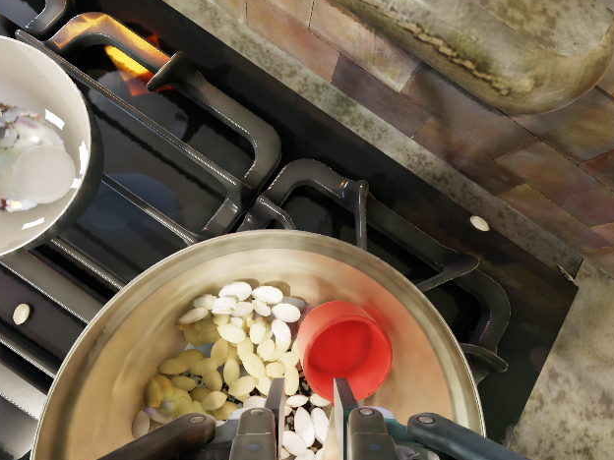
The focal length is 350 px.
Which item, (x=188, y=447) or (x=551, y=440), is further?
(x=551, y=440)

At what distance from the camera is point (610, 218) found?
0.906 ft

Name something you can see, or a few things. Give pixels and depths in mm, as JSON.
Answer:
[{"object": "grate", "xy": [95, 27], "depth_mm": 286}]

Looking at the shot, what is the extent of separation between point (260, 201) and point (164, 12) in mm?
222

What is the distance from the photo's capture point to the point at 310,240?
0.159 m

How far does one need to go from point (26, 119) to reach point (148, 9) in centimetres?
16.8

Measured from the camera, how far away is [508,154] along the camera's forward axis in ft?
0.928

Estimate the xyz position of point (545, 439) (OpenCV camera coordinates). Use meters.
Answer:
(0.207, 0.183, 0.301)

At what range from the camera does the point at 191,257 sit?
0.153m

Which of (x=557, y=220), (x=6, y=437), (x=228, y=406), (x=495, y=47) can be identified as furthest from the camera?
(x=557, y=220)

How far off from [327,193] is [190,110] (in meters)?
0.145

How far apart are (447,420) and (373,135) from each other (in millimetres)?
269

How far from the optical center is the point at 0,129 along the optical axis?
0.226m

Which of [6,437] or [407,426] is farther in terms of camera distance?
[6,437]

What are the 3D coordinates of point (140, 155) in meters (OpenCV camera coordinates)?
(-0.144, -0.064, 0.297)

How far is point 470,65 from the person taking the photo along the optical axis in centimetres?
16.9

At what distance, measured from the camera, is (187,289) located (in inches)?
7.52

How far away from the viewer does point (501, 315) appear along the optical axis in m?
0.285
